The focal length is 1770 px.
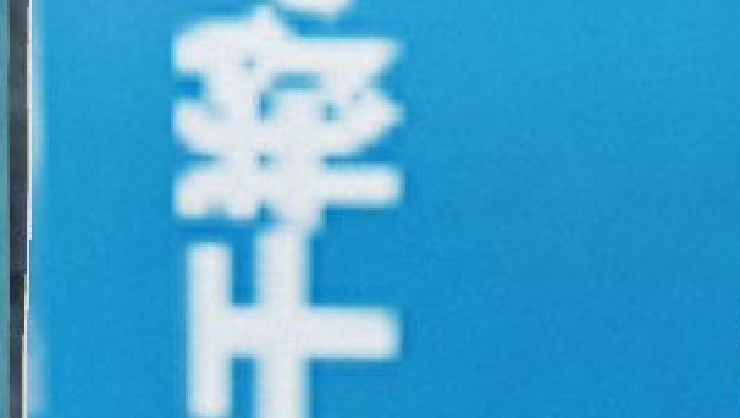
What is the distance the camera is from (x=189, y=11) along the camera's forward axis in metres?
0.117

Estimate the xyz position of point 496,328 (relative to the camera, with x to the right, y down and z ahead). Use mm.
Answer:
(9, 8, 122)

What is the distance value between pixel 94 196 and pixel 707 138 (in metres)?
0.042

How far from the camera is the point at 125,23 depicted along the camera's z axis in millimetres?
117

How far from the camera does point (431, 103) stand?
0.119m

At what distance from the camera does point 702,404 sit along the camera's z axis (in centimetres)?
12.3

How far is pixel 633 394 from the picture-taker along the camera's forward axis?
0.123 metres

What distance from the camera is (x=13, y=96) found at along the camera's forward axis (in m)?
0.242

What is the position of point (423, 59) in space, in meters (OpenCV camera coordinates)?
(0.004, -0.010, 0.119)

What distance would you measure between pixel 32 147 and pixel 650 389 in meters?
0.045

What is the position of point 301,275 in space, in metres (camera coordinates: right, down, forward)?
(-0.005, 0.005, 0.122)

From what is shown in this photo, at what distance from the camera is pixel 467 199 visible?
0.121 metres

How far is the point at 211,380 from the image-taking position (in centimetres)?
12.2

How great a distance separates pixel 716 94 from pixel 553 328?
0.019 m

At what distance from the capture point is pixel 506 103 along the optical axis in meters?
0.120
